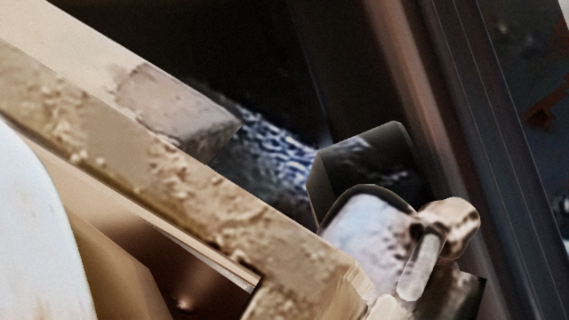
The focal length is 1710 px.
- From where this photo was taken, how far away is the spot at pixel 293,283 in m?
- 0.295 m
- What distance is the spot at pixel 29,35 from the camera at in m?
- 0.466 m
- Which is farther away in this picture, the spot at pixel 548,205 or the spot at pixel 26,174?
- The spot at pixel 548,205
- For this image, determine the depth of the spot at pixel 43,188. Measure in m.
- 0.294 m
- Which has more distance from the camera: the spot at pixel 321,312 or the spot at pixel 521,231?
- The spot at pixel 521,231
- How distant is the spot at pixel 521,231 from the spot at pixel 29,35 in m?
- 0.169 m
